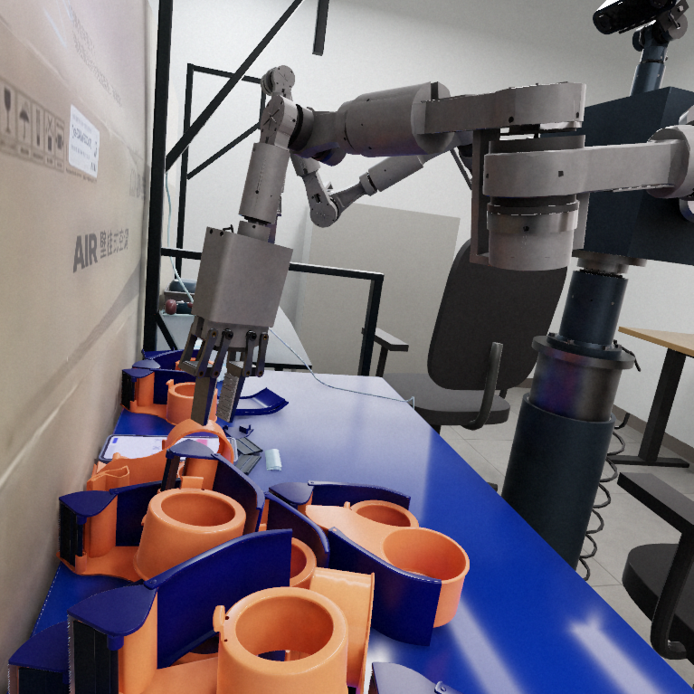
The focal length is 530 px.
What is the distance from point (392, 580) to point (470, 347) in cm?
145.9

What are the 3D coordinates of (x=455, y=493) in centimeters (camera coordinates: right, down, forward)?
(14.8, 19.9, 72.6)

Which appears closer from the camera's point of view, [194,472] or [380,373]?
[194,472]

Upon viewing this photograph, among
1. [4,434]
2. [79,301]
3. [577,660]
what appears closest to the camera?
[4,434]

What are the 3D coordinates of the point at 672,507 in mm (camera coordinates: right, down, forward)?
(549, 270, 901)

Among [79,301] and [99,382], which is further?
[99,382]

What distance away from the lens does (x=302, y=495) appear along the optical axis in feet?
1.792

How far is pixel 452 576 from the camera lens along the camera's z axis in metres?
0.495

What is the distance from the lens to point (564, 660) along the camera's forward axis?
457mm

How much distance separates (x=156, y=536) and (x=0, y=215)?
237mm

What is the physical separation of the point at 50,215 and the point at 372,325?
0.865 metres

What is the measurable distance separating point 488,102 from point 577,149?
72 mm

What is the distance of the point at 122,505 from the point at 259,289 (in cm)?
25.6

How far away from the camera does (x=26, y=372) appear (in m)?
0.380

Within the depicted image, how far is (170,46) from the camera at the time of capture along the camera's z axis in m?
0.978

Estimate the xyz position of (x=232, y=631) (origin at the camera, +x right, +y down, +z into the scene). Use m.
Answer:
(-0.065, 0.163, 0.306)

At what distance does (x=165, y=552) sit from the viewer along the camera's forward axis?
0.385 metres

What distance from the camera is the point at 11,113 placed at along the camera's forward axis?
32.5cm

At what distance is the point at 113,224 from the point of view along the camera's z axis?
2.426 feet

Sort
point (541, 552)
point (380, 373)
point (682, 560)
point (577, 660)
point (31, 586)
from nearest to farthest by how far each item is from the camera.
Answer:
point (31, 586)
point (577, 660)
point (541, 552)
point (682, 560)
point (380, 373)

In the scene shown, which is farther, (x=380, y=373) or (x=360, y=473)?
(x=380, y=373)

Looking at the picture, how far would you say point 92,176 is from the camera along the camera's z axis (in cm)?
58.4

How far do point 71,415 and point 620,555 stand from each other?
6.910 ft
